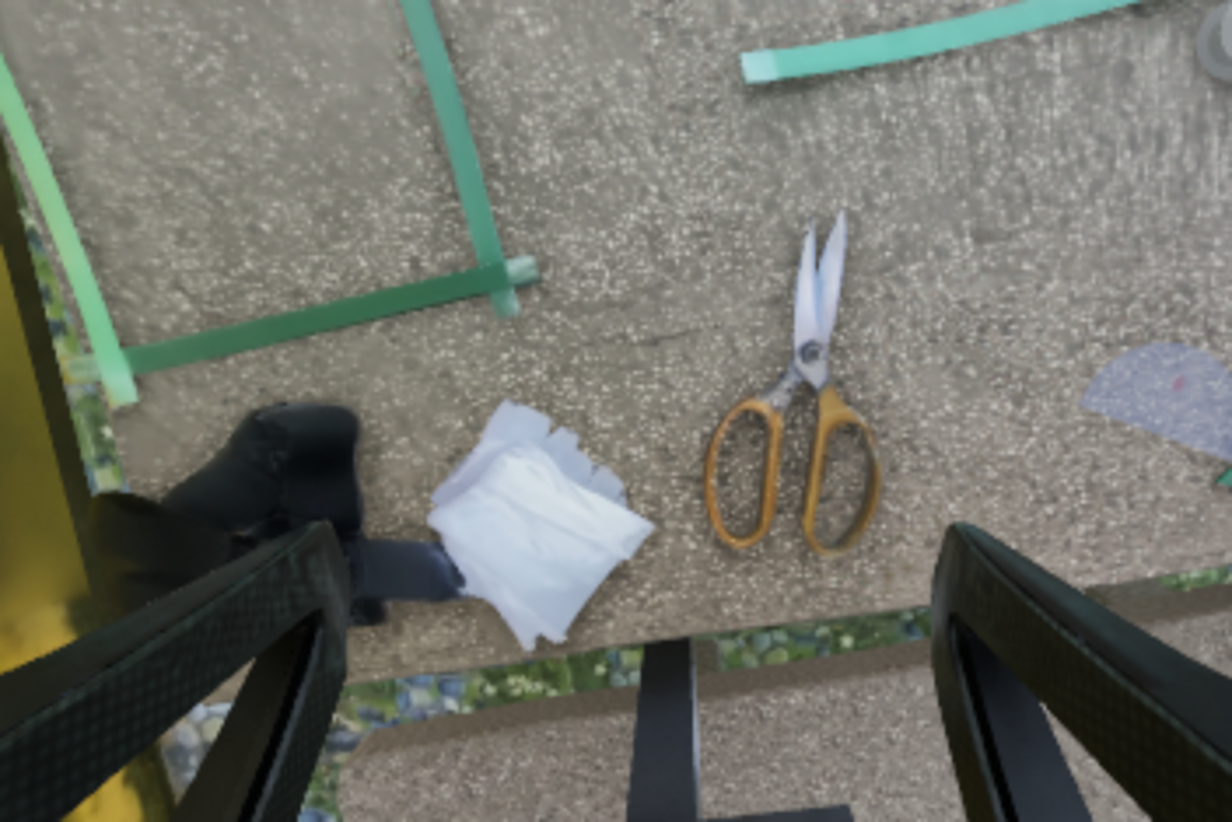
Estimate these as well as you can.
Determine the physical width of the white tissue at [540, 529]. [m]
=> Maybe 0.114 m.
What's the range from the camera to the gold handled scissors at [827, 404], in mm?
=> Around 403 mm.
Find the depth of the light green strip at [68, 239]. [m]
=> Somewhere near 0.404 m.
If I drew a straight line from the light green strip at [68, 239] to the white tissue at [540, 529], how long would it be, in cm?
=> Close to 32.5 cm.
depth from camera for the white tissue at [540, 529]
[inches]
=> Around 16.1 in.
